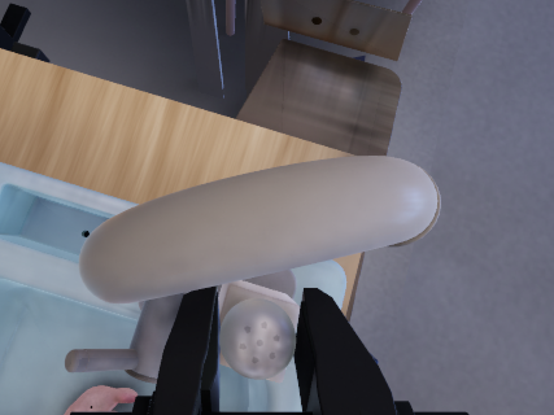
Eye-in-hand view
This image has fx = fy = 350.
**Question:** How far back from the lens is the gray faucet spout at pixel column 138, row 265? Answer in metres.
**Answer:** 0.057 m

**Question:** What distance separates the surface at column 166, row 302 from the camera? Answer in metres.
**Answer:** 0.154 m

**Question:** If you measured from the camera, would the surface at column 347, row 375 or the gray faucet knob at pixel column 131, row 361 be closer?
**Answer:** the surface at column 347, row 375

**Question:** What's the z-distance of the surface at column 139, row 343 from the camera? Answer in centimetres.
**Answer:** 15.1 cm

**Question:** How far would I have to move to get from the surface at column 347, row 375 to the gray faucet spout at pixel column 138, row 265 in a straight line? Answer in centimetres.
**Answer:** 6.1 cm

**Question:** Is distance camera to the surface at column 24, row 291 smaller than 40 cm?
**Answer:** yes

